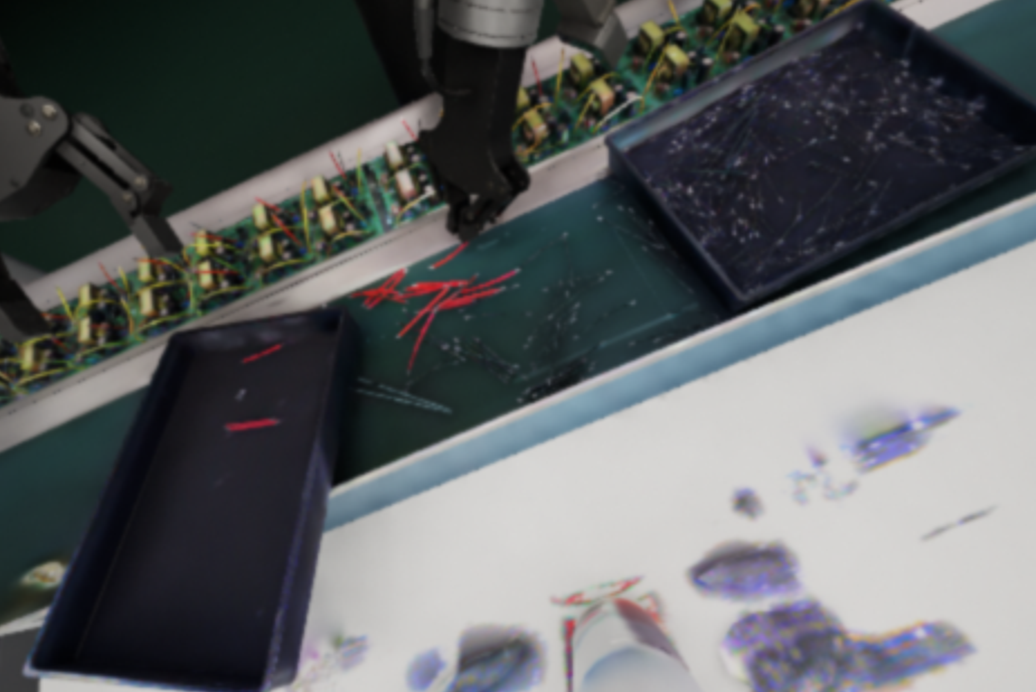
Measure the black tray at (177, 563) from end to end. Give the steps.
True size ≈ 24.5 cm
Edges: (156, 689), (224, 322)
Apparent size = √((224 - 156)² + (689 - 322)²) = 373 px
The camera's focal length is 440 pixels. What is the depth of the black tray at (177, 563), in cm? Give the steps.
Distance = focal length · true size / apparent size = 440 · 24.5 / 373 = 28.9 cm
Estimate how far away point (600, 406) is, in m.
0.402
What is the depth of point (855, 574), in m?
0.307
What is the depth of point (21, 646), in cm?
67.2
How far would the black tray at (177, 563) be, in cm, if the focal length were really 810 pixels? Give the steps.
Distance = focal length · true size / apparent size = 810 · 24.5 / 373 = 53.2 cm
